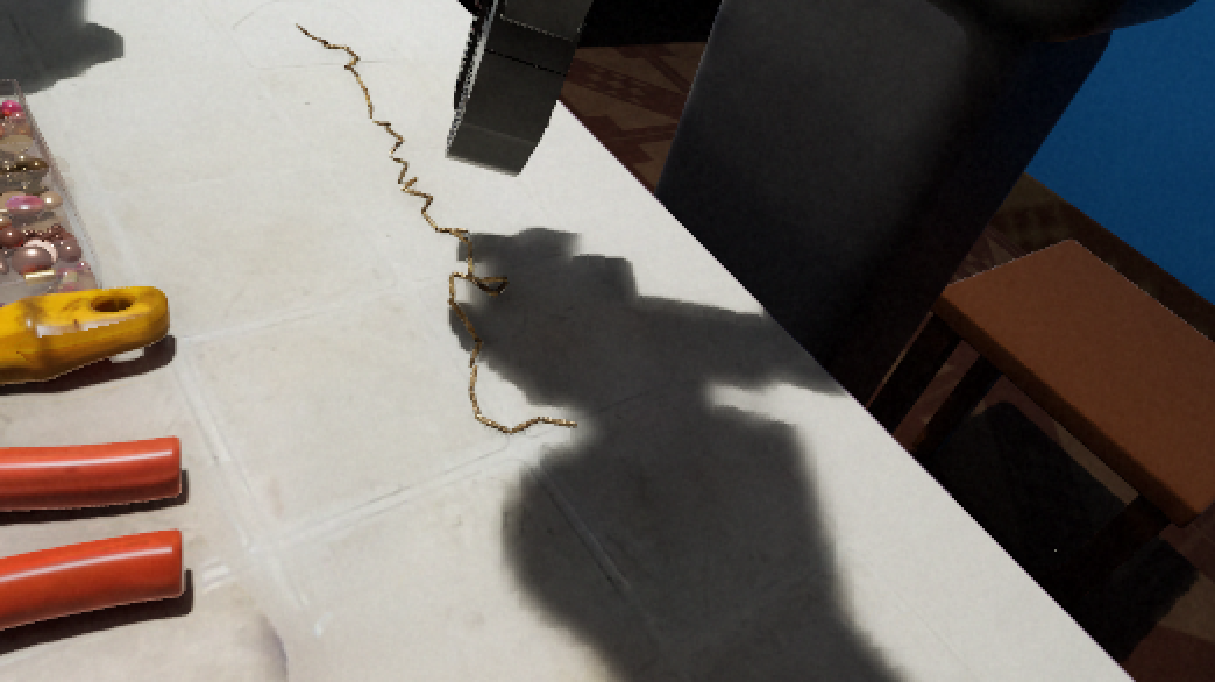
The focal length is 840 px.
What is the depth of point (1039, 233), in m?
1.96
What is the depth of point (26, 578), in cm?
21.2
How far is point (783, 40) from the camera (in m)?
0.46
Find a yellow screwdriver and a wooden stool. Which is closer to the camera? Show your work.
Yellow screwdriver: pixel (61, 324), depth ≈ 27.1 cm
Wooden stool: pixel (1092, 341), depth ≈ 96.5 cm
Comparison: 27.1 < 96.5
Answer: yellow screwdriver
